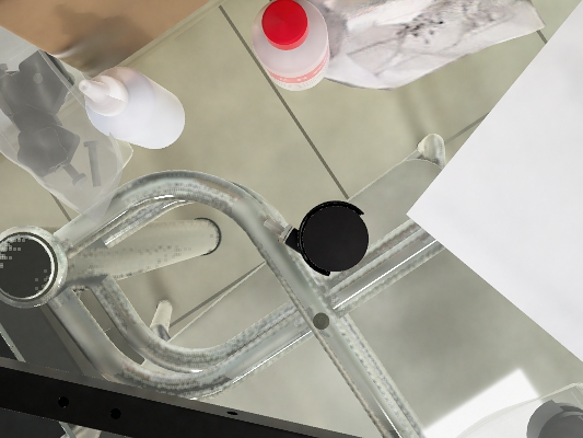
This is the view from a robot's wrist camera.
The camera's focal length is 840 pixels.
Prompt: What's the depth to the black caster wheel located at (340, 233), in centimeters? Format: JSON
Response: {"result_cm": 49.2}

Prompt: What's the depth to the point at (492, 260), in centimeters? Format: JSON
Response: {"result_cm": 52.2}

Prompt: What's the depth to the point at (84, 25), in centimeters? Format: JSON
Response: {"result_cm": 44.3}

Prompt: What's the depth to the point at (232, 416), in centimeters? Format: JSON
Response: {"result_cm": 51.5}

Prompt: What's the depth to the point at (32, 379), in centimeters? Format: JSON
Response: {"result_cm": 51.8}

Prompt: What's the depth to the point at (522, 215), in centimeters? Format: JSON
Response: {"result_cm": 52.0}

